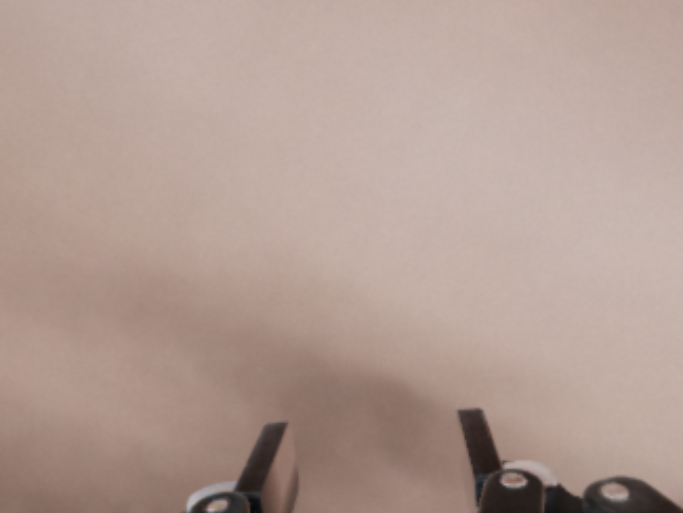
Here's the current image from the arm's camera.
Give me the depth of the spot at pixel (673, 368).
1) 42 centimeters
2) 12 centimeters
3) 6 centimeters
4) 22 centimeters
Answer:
4)
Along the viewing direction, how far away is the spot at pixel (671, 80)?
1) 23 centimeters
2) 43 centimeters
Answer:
1)
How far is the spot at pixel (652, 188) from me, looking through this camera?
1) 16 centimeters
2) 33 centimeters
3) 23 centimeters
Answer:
3)
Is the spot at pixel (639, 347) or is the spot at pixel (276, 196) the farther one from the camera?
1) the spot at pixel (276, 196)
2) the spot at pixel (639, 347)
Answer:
1)
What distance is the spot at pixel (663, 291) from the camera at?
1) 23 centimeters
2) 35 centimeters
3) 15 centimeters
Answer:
1)
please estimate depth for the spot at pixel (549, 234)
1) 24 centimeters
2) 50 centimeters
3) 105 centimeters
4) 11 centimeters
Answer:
1)
